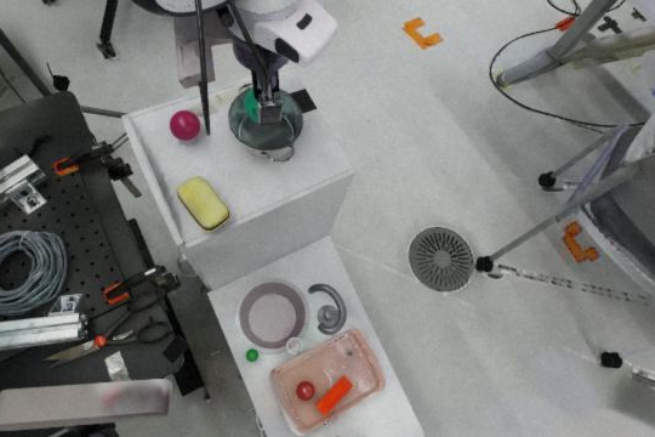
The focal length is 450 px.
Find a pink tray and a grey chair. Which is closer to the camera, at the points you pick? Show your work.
Pink tray: at (286, 379), depth ≈ 96.4 cm
Grey chair: at (647, 181), depth ≈ 106.0 cm
Depths: 96.4 < 106.0
Answer: pink tray
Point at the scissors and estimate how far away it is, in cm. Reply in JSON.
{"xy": [90, 345], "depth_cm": 73.9}
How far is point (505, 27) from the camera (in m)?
2.052
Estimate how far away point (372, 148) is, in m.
1.761
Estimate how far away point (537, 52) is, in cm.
202.4
